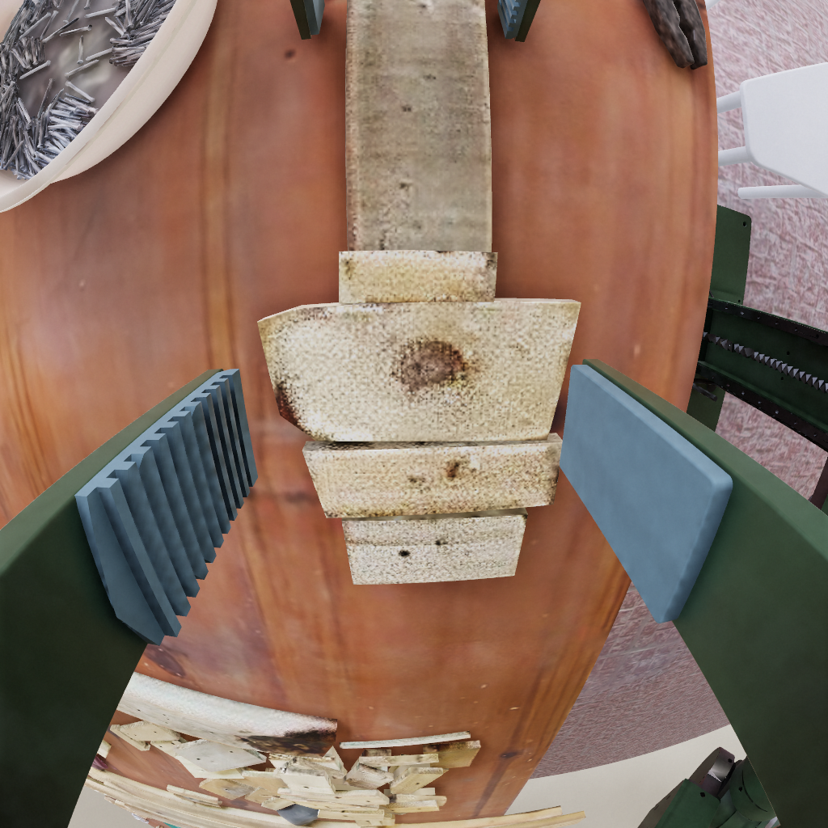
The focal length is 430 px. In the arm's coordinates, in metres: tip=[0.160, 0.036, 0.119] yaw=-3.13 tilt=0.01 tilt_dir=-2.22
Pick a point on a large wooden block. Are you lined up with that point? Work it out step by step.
Large wooden block: at (462, 397)
Spot straight below the gripper: (401, 352)
Error right in the picture ≈ 0.020 m
Error up in the picture ≈ -0.016 m
Picture right, in the arm's axes = (cos(yaw), sin(yaw)) = (cos(-3.13), sin(-3.13)) = (-1.000, -0.012)
Picture up, in the arm's axes = (-sin(yaw), cos(yaw)) = (0.012, -1.000)
Move = error right * picture right + error up * picture up = 0.020 * (-1.000, -0.012) + (-0.016) * (0.012, -1.000) = (-0.020, 0.016) m
New position = tip + move = (0.160, 0.036) + (-0.020, 0.016) = (0.140, 0.052) m
Length of the move = sqrt((-0.020)^2 + 0.016^2) = 0.026 m
Lined up (within 0.02 m)? 0.026 >= 0.02, so no
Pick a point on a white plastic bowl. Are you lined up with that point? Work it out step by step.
White plastic bowl: at (162, 63)
Spot straight below the gripper: (401, 352)
Error right in the picture ≈ -0.080 m
Error up in the picture ≈ 0.112 m
Picture right, in the arm's axes = (cos(yaw), sin(yaw)) = (cos(-3.13), sin(-3.13)) = (-1.000, -0.012)
Picture up, in the arm's axes = (-sin(yaw), cos(yaw)) = (0.012, -1.000)
Move = error right * picture right + error up * picture up = -0.080 * (-1.000, -0.012) + 0.112 * (0.012, -1.000) = (0.081, -0.111) m
New position = tip + move = (0.160, 0.036) + (0.081, -0.111) = (0.241, -0.075) m
Length of the move = sqrt(0.081^2 + (-0.111)^2) = 0.137 m
Lined up (within 0.02 m)? 0.137 >= 0.02, so no
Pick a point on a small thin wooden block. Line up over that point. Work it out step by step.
Small thin wooden block: at (466, 277)
Spot straight below the gripper: (401, 352)
Error right in the picture ≈ 0.021 m
Error up in the picture ≈ 0.024 m
Picture right, in the arm's axes = (cos(yaw), sin(yaw)) = (cos(-3.13), sin(-3.13)) = (-1.000, -0.012)
Picture up, in the arm's axes = (-sin(yaw), cos(yaw)) = (0.012, -1.000)
Move = error right * picture right + error up * picture up = 0.021 * (-1.000, -0.012) + 0.024 * (0.012, -1.000) = (-0.021, -0.024) m
New position = tip + move = (0.160, 0.036) + (-0.021, -0.024) = (0.139, 0.012) m
Length of the move = sqrt((-0.021)^2 + (-0.024)^2) = 0.032 m
Lined up to begin with (within 0.02 m)? 0.032 >= 0.02, so no
